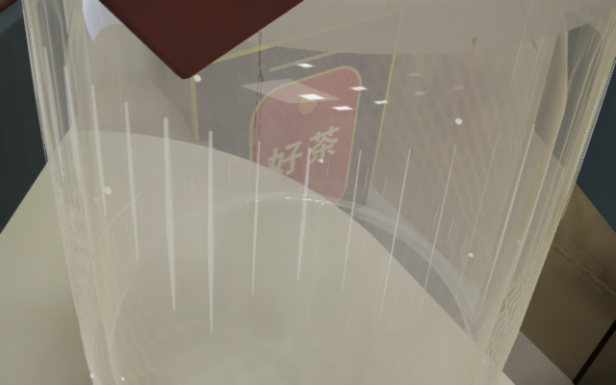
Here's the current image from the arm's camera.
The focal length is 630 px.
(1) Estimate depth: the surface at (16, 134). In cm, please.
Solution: 7.4 centimetres
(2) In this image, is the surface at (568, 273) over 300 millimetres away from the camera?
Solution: yes
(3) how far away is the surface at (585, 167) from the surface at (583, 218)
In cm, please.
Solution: 61.1 centimetres
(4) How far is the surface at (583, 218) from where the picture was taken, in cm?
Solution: 64.4 centimetres
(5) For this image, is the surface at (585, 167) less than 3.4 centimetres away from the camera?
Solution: no
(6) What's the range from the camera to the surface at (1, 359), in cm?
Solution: 27.5 centimetres
